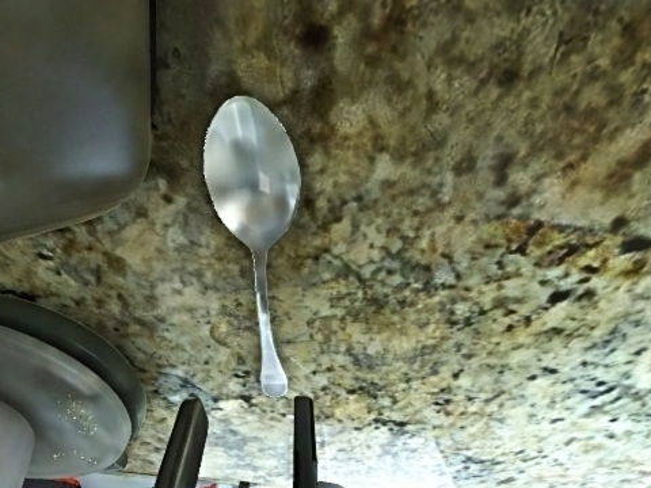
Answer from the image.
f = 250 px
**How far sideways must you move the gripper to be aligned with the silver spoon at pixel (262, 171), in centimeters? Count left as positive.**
-0.3

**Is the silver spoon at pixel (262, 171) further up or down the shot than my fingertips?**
up

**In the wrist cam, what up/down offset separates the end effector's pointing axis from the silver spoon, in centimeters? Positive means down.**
-8.7

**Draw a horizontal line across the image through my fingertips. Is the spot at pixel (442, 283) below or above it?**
above

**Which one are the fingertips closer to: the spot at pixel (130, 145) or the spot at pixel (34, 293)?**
spot at pixel (130, 145)

